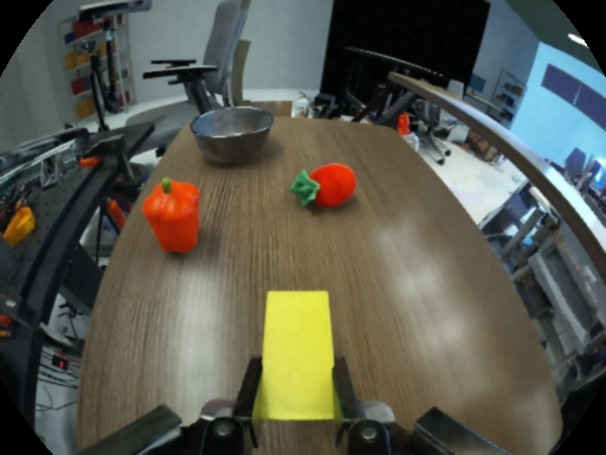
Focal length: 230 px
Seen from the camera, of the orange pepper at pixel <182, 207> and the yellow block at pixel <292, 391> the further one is the orange pepper.
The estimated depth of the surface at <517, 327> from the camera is 15.8 centimetres.
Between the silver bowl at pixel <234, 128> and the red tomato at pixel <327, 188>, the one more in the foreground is the red tomato.
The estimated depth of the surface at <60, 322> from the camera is 60.1 centimetres.
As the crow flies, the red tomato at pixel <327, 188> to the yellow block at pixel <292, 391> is 18.4 centimetres.
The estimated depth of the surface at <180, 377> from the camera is 11.9 centimetres.
